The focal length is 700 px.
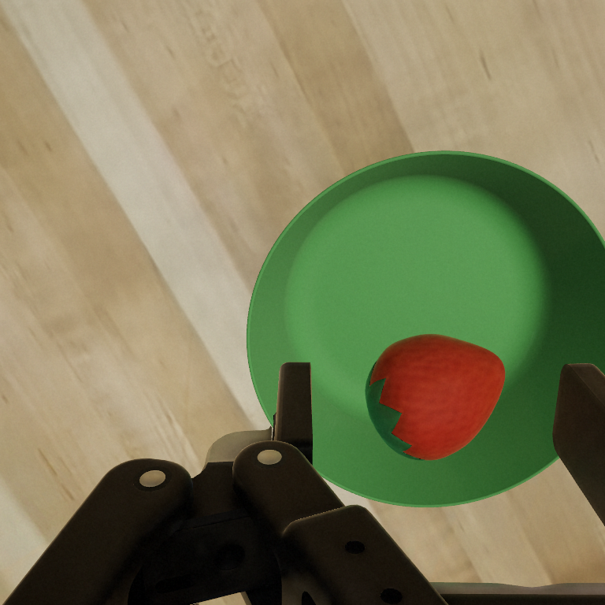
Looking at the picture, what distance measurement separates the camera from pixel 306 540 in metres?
0.09

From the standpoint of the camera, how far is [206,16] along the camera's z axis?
242 mm

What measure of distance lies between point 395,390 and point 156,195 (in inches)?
4.42

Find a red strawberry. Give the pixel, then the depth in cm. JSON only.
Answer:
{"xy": [430, 422], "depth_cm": 23.1}

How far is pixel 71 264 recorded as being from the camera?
0.27 metres

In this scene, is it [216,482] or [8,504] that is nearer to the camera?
[216,482]

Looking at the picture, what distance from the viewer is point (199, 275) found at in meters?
0.27

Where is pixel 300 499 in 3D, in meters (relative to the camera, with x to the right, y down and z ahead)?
(0.000, 0.029, 0.104)

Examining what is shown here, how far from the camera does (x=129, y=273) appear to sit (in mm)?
268

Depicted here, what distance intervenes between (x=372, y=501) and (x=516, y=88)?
0.566 feet

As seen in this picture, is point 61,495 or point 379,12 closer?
point 379,12

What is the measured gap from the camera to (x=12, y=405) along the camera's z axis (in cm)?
28.4

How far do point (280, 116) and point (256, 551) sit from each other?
0.574 feet

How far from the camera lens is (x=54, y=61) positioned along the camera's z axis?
0.25m

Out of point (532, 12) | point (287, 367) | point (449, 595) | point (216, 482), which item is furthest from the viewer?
point (532, 12)

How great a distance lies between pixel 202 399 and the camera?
0.28 meters

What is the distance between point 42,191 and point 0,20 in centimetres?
5.9

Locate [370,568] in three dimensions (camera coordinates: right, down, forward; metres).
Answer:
(0.008, 0.032, 0.084)
